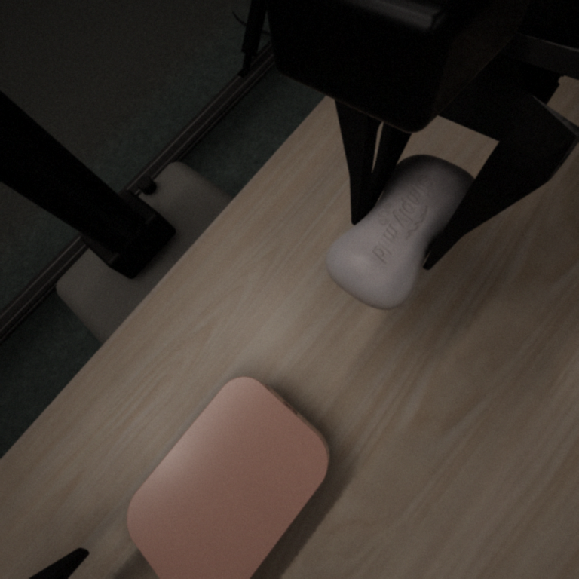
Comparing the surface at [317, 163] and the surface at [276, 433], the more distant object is the surface at [317, 163].
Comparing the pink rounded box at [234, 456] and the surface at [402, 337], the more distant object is the surface at [402, 337].
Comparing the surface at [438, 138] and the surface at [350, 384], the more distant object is the surface at [438, 138].
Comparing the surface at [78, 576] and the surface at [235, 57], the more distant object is the surface at [235, 57].
